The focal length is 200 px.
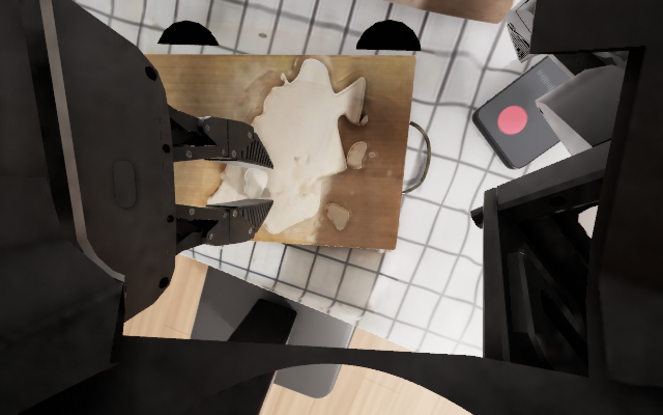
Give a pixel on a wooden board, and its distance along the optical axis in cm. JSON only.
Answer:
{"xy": [369, 213], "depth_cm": 20.9}

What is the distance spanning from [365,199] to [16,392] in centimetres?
20.6

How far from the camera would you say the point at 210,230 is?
0.371 feet

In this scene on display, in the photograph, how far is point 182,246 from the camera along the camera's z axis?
0.098m

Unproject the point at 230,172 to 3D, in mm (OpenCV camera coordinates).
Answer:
(-108, -37, 210)

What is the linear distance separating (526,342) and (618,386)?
0.020m

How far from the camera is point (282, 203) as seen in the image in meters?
0.210

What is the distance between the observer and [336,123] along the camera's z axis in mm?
198

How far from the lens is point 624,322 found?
0.010 metres

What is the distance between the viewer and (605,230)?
0.56 inches

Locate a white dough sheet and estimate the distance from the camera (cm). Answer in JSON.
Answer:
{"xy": [303, 129], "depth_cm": 19.9}

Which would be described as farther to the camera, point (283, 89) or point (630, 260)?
point (283, 89)

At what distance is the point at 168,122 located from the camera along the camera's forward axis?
6.7 cm

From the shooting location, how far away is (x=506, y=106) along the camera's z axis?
0.625 feet

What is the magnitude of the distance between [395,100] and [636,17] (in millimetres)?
213

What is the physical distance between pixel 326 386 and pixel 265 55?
3.151ft

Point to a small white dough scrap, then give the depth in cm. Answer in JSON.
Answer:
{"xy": [255, 177], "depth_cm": 19.8}

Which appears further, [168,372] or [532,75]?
[532,75]

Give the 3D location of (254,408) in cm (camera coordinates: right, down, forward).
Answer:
(-15.3, 39.7, 38.9)

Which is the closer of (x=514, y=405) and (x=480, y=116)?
(x=514, y=405)
